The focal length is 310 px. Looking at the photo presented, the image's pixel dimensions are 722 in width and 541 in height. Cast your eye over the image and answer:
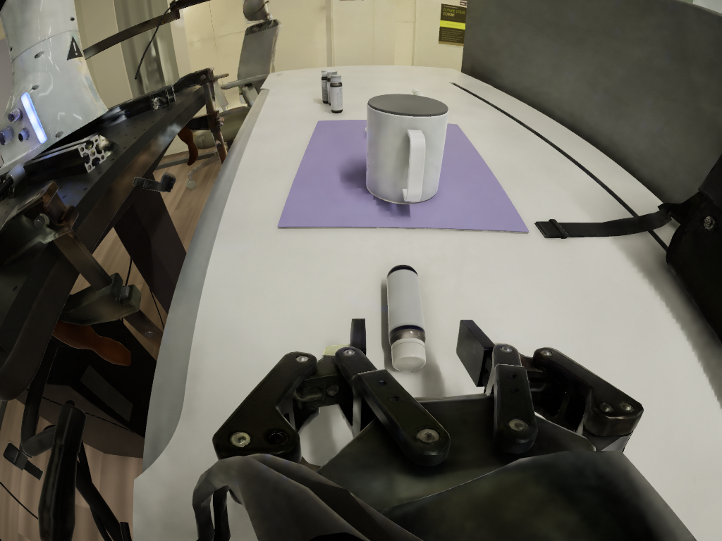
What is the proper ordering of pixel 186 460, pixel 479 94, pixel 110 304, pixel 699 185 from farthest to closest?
pixel 479 94 → pixel 699 185 → pixel 110 304 → pixel 186 460

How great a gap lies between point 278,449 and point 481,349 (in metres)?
0.10

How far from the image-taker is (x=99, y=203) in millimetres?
206

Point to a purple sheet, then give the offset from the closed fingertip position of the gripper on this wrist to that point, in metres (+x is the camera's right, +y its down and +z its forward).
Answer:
(313,192), offset (-0.082, -0.123, 0.170)

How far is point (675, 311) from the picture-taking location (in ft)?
0.70

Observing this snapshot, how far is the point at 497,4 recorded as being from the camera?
71.4 cm

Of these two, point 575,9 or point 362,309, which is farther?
point 575,9

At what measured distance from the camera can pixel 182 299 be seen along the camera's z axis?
240 mm

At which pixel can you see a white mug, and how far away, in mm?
(419, 121), 259 mm

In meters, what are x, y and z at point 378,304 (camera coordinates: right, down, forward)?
(0.013, 0.026, 0.234)

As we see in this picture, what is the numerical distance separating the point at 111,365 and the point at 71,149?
0.52m

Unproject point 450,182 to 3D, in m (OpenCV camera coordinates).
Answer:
(0.109, -0.109, 0.362)

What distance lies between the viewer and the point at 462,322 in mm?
163

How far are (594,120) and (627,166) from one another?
0.478ft

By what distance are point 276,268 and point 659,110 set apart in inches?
29.02

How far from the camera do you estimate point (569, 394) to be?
9.7 centimetres

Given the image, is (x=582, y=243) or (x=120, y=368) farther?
(x=120, y=368)

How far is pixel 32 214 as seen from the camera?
12.1 centimetres

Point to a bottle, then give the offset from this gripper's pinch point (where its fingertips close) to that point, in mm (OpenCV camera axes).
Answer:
(401, 277), offset (1, -31, 50)

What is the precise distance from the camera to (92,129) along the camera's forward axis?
0.34 m
